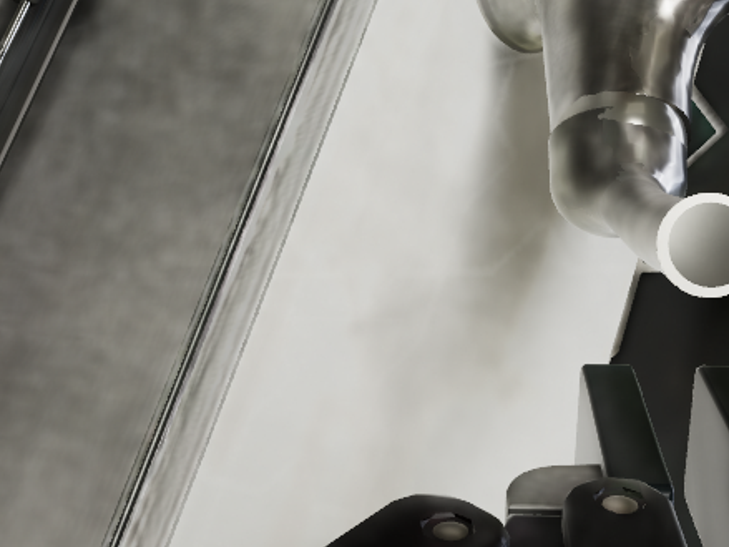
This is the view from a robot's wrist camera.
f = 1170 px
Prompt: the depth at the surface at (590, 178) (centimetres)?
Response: Roughly 29.1 cm.

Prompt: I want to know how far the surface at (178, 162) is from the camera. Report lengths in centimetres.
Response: About 38.3 cm.

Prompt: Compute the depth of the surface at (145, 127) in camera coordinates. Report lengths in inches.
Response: That's 16.2 in.

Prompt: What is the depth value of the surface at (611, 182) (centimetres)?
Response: The depth is 28.4 cm.

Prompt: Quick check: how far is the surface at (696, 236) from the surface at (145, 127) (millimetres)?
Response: Around 250 mm, point to point.

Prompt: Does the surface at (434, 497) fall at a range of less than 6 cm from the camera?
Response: No

